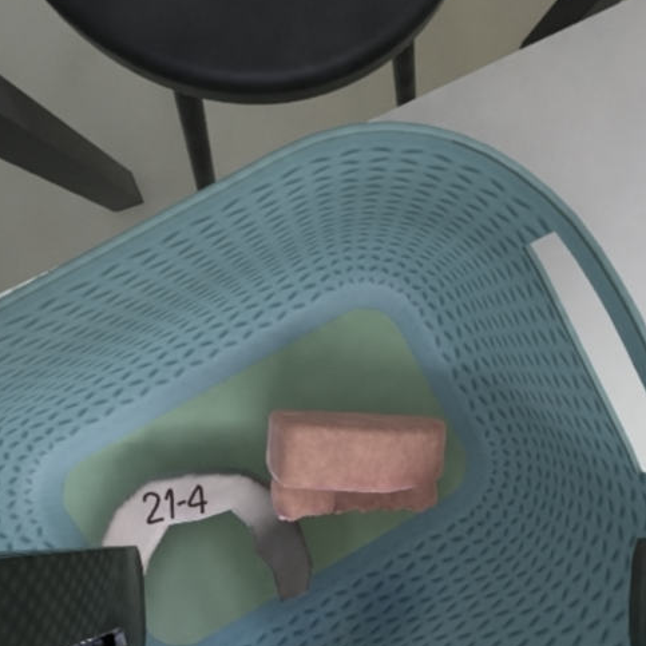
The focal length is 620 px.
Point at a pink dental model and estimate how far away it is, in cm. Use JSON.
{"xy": [401, 448], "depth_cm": 15.7}
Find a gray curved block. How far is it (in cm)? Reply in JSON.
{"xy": [256, 504], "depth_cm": 17.1}
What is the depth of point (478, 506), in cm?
19.5
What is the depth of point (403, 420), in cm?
17.3
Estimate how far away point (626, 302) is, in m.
0.098
